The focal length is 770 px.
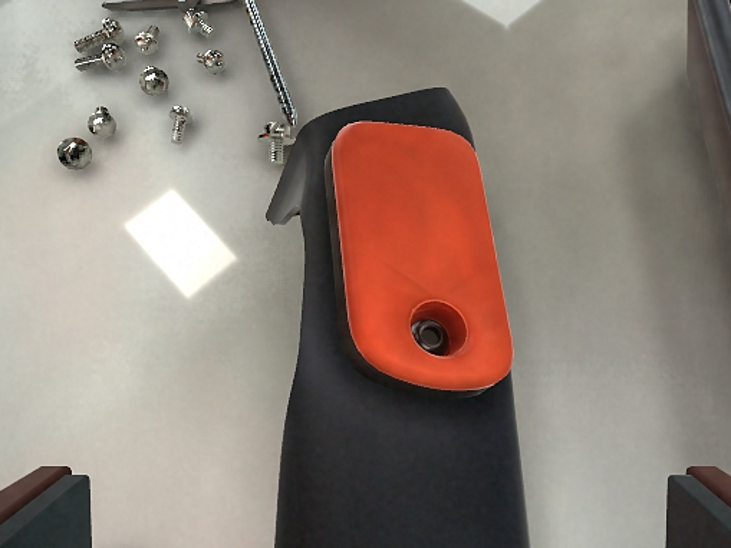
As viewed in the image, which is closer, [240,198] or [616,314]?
[616,314]

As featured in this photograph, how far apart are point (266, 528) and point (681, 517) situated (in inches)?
6.24

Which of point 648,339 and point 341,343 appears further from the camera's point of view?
point 648,339

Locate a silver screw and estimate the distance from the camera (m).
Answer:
(82,154), 0.323 m

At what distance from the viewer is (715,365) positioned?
22.7 cm

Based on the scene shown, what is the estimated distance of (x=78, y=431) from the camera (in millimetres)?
264

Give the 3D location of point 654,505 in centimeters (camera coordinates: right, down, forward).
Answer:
(8.1, 6.5, 21.0)

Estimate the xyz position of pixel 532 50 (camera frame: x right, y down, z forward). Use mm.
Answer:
(68, -91, 311)

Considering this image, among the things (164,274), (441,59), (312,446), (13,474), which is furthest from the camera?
(441,59)

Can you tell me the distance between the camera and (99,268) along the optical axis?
0.985ft

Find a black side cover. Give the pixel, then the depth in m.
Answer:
(414, 468), 0.171 m

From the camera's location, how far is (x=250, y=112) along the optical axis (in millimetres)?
328

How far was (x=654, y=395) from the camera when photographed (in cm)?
22.7

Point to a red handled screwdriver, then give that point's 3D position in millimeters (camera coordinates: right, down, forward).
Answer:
(275, 66), at (-37, -85, 316)

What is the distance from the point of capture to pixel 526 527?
0.587 ft

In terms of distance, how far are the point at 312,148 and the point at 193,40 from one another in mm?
173

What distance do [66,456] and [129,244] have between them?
0.085 metres

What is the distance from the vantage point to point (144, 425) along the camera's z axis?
260mm

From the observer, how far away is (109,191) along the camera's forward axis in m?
0.321
